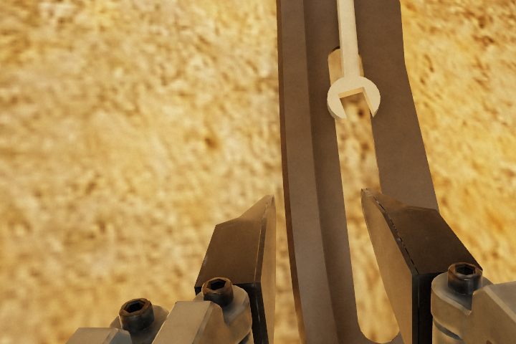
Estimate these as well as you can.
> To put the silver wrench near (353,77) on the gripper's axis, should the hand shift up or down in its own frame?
Up.
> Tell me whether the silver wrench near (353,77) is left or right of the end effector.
Right.
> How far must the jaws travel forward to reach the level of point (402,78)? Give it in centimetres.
7.3 cm.
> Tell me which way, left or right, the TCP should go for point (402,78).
Right.
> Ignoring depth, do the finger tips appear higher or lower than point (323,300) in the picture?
Higher.
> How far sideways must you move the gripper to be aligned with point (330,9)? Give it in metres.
0.011 m right.
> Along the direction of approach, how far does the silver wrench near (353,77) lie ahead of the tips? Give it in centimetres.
7.0 cm.
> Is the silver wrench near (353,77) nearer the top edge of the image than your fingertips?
Yes.
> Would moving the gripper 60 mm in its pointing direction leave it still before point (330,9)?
Yes.
